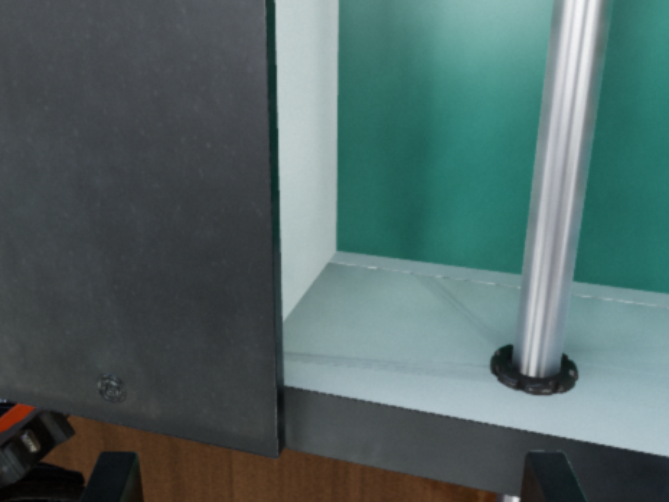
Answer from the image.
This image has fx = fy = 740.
Guess how far the surface at (607,434) is from the lens. Measure in cm. Digits only. -> 22.1
Find the depth of the surface at (153,230). Measure in cm. Digits only. -> 22.6
Estimate the camera's range to the surface at (433,413). Measure in cm. Digits only. -> 23.0
Which one's further back, the surface at (312,423) or the surface at (482,155)? -> surface at (482,155)
Estimate the distance between the camera and the surface at (58,352). Measure in cm. Digits only. -> 25.9
how far away is the surface at (470,2) from the camera in this shot
Measure in cm. Digits only. -> 28.3
